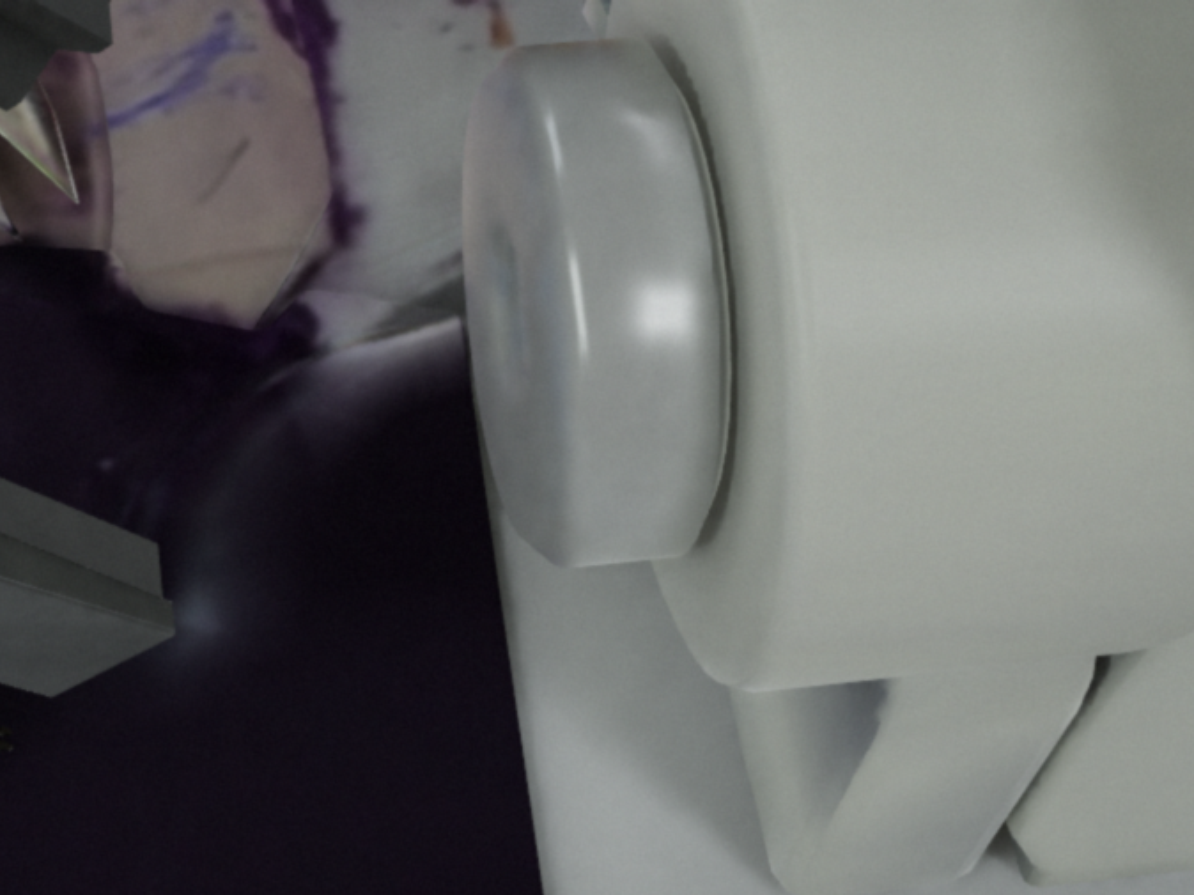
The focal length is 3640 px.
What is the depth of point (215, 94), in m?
0.585
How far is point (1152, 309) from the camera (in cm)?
41.8
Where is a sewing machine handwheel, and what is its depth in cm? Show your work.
Location: (638, 270)
Opposite edges: (571, 42), (623, 561)
Span in pixels = √((623 − 571)² + (561 − 42)²) = 522 px
Physical span ≈ 6.4 cm
Depth = focal length × physical span ÷ span in pixels = 3640 × 6.4 ÷ 522 = 44.6 cm
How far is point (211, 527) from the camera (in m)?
0.555
